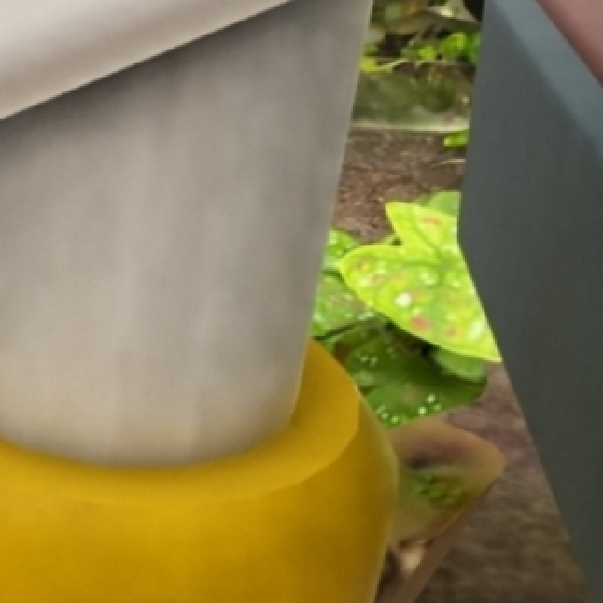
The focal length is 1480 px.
Question: Which is closer: the point at 252,542, the point at 562,172?
Answer: The point at 252,542, by the look of it.

Question: distance camera the point at 83,430
A rough figure will do.
Answer: Depth: 6 cm.

Question: For the point at 357,193 and the point at 527,88, whose distance to the camera is larger?
Answer: That would be the point at 357,193.

Question: Looking at this photo, is the point at 532,588 farther from the camera than the point at 340,458? True or false?
Answer: True.

Question: Measure the point at 83,430 to the point at 357,193, straight line. A rough figure will do.
Answer: approx 147 cm

